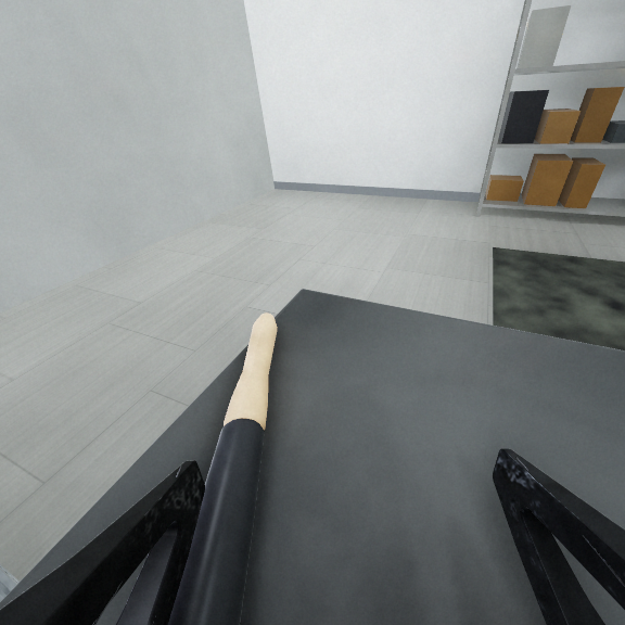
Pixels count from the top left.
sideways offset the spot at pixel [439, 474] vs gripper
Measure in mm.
right by 40 mm

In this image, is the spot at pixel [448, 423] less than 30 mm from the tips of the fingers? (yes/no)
no

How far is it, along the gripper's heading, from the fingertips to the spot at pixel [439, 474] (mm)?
18 mm

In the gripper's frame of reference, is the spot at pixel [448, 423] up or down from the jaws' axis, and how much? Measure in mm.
down by 25 mm

